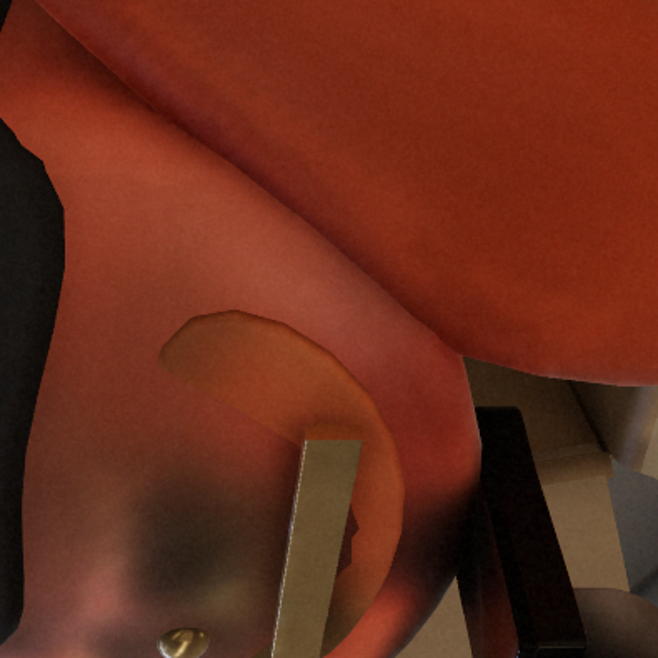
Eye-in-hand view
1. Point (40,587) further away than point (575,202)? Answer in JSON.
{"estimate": true}
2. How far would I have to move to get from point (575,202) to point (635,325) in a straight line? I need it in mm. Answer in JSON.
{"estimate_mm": 18}
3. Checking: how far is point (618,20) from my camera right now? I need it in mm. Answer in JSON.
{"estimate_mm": 89}
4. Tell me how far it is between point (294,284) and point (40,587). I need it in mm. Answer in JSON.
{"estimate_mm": 54}
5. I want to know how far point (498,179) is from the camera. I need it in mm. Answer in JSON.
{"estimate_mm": 92}
